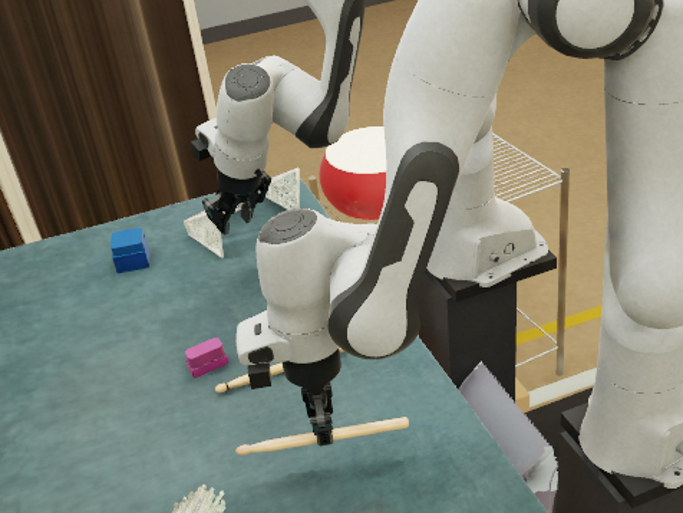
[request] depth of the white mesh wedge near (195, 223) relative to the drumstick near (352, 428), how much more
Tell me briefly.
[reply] About 1.8 feet further away.
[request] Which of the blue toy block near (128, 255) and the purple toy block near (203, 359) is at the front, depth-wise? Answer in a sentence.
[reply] The purple toy block is nearer the lens.
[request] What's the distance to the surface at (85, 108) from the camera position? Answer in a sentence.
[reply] I'd say 6.7 feet.
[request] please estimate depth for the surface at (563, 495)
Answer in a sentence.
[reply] The surface at (563, 495) sits about 4.2 feet away.
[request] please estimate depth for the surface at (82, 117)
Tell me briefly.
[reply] Looks like 6.7 feet.
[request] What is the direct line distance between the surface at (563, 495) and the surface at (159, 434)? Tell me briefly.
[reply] Around 2.0 feet, point to point.
